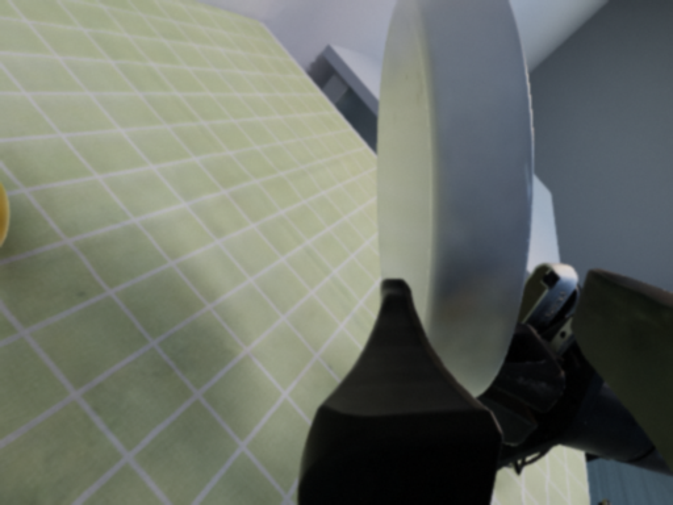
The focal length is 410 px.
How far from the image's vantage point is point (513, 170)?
0.103m

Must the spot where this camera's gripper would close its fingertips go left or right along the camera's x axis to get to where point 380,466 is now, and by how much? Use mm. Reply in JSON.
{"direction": "left", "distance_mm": 40}

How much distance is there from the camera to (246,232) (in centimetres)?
34.7

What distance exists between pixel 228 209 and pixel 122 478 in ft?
0.701

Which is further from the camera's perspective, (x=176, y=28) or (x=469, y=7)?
(x=176, y=28)

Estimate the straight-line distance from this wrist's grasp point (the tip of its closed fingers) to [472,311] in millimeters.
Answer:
7

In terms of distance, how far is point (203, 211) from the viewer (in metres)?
0.327

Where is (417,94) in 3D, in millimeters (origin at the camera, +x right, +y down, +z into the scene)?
(27, -53, 134)

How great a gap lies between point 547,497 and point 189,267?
41.2 centimetres

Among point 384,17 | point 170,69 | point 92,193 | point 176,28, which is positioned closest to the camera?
point 92,193

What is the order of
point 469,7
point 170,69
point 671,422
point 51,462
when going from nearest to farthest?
point 671,422 < point 469,7 < point 51,462 < point 170,69

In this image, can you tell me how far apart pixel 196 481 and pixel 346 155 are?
0.469 m

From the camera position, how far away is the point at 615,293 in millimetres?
103

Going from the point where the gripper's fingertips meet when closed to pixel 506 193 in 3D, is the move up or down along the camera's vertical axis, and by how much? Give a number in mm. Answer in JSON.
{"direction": "up", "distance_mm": 29}

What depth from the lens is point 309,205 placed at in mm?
440

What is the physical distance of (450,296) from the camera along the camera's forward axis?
4.66 inches

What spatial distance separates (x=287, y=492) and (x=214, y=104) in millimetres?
374

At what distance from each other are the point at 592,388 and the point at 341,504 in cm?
21.3

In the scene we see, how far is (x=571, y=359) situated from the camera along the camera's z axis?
222 mm

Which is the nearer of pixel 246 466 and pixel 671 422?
pixel 671 422

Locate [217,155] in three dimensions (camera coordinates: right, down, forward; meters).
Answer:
(-0.112, -0.091, 0.383)

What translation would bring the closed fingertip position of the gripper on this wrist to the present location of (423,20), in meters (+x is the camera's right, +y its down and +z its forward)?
(-0.018, -0.085, 0.004)

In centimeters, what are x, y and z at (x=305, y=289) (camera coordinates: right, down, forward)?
(-2.7, 3.3, 35.3)

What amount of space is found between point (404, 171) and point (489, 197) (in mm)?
63

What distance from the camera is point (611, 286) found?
0.104 metres

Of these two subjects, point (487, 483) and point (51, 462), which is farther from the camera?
point (51, 462)

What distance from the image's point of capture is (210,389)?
9.52 inches
